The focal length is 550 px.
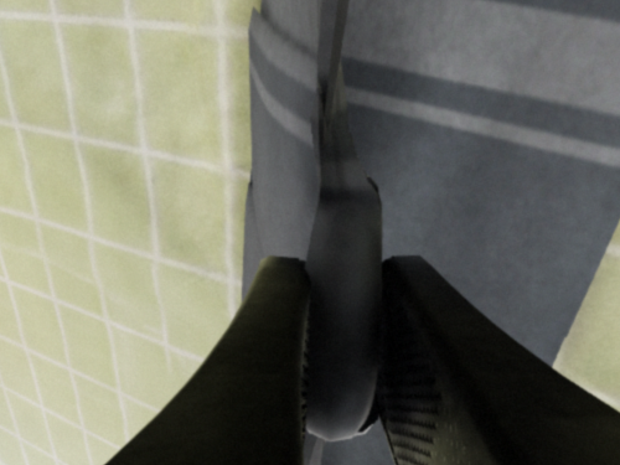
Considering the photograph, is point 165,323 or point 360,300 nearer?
point 360,300

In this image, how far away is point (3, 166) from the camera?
0.264 metres

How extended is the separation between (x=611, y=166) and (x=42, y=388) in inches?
13.17

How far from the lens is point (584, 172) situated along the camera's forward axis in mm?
135

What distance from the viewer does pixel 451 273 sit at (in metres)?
0.162

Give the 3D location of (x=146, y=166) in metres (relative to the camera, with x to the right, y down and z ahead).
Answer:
(-0.066, -0.026, 0.218)

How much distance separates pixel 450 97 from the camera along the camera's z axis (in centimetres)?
14.2

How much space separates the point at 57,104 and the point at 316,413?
199 mm

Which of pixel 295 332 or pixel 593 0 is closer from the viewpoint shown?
pixel 295 332

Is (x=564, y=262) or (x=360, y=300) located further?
(x=564, y=262)

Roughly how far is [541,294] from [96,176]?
7.14 inches

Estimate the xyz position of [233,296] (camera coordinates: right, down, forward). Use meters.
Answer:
(-0.032, 0.027, 0.224)

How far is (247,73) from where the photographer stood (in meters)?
0.180

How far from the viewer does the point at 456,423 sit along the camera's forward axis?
2.16 inches

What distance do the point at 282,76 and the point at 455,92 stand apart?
0.177 ft

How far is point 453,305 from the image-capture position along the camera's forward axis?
7.0 centimetres

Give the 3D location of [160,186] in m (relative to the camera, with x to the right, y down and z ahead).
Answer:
(-0.060, -0.019, 0.218)

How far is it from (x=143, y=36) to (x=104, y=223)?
0.293 ft

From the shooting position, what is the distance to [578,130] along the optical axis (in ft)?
0.433

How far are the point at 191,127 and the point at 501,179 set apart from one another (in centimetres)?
11.1

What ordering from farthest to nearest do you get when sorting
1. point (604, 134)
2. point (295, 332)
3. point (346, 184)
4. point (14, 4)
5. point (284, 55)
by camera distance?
point (14, 4)
point (604, 134)
point (284, 55)
point (346, 184)
point (295, 332)

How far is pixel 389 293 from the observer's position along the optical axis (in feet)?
0.270

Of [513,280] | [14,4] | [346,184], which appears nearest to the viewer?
[346,184]
